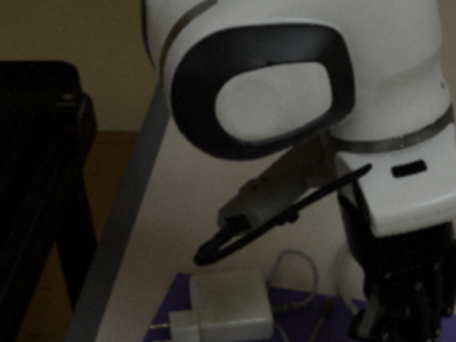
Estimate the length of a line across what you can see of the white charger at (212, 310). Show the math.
Physical size ≈ 9.0 cm
Edges: (169, 318), (269, 300)
Apparent size = √((269 - 169)² + (318 - 300)²) = 102 px
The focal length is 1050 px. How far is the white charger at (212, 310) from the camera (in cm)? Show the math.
Depth = focal length × physical size / apparent size = 1050 × 9.0 / 102 = 92.6 cm
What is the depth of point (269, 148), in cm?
63.3
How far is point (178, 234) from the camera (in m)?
1.048
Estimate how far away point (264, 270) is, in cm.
99.6
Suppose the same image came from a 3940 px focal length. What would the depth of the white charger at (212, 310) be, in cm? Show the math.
Depth = focal length × physical size / apparent size = 3940 × 9.0 / 102 = 347.6 cm
